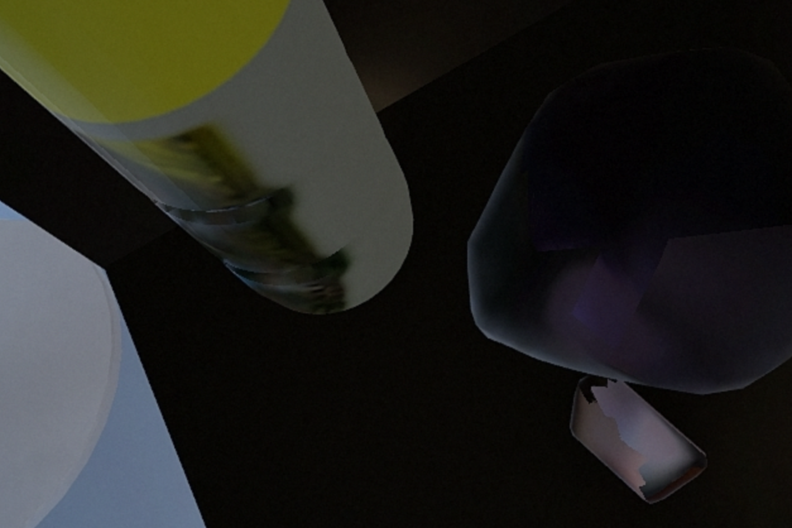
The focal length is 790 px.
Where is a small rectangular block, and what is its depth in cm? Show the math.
Pixel: (665, 449)
Endpoints: (606, 465), (655, 409)
Size in pixels = sqrt((655 - 606)**2 + (465 - 409)**2) = 74 px
Actual size ~ 2.4 cm
Distance = focal length * actual size / size in pixels = 790 * 2.4 / 74 = 25.6 cm
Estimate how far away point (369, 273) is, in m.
0.289
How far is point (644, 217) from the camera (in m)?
0.196
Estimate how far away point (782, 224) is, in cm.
19.3
